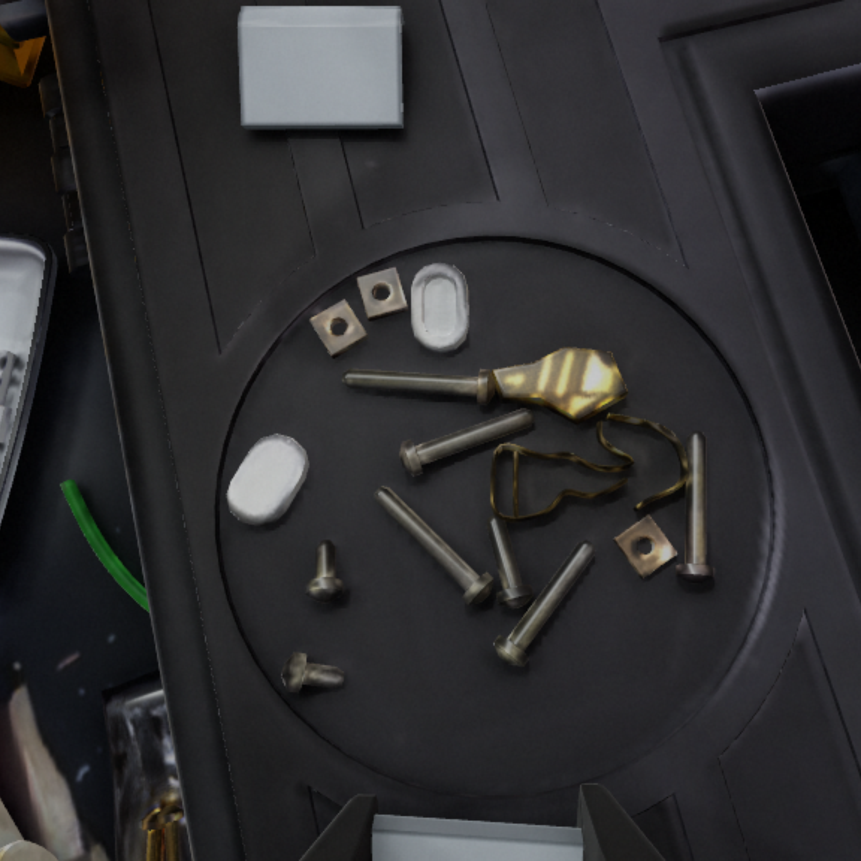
Q: How much farther forward along the approach axis is the loose screw seen at (697, 513) than the fingertips?
A: Around 3.0 cm.
Q: Horizontal and vertical move so the jaws point at the loose screw seen at (697, 513)?
A: Right: 3.4 cm, up: 3.2 cm.
Q: How far do I need to slide sideways to line up with the shiny brass plate seen at (577, 390)?
A: Right: 1.6 cm.
Q: Could you work out the full three-part move from my fingertips to the rectangular cover seen at (283, 84)?
A: Left: 3.4 cm, up: 9.7 cm, forward: 6.4 cm.
Q: How far forward of the tool tip is the shiny brass plate seen at (577, 390), along the tool axis?
A: Around 4.0 cm.
